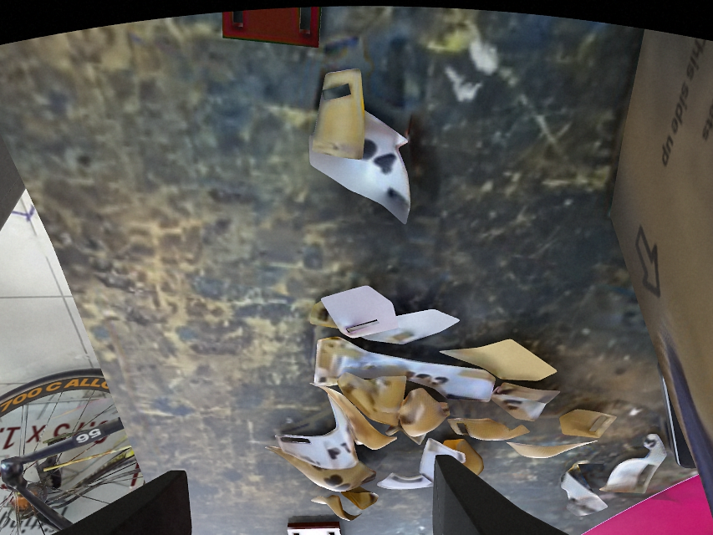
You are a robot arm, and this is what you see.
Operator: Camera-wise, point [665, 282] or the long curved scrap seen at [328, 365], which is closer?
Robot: point [665, 282]
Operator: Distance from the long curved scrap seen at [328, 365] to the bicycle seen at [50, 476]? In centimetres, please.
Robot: 159.4
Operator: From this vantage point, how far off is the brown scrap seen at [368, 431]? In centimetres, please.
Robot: 31.7
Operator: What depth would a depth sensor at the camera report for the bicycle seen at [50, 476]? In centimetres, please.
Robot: 168.1
